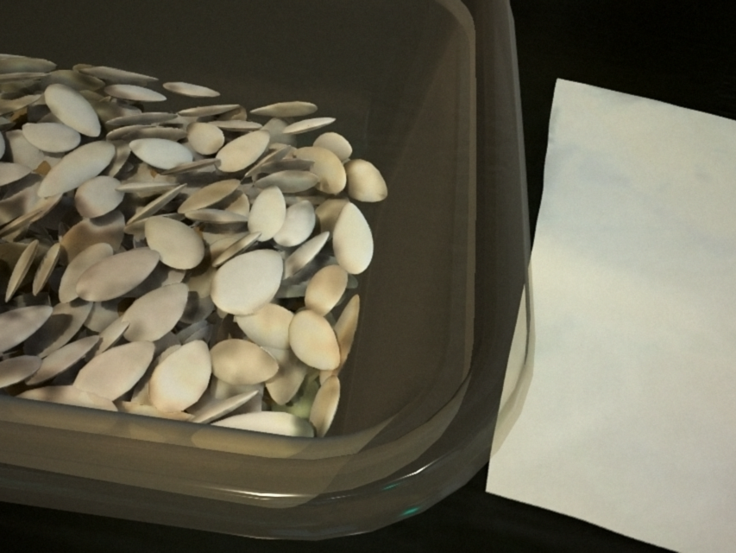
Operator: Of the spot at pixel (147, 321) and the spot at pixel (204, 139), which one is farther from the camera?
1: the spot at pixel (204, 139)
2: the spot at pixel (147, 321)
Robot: 1
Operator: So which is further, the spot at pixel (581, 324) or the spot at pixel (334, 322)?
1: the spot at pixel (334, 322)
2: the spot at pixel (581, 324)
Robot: 2
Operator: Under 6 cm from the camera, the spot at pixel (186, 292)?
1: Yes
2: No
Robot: 2
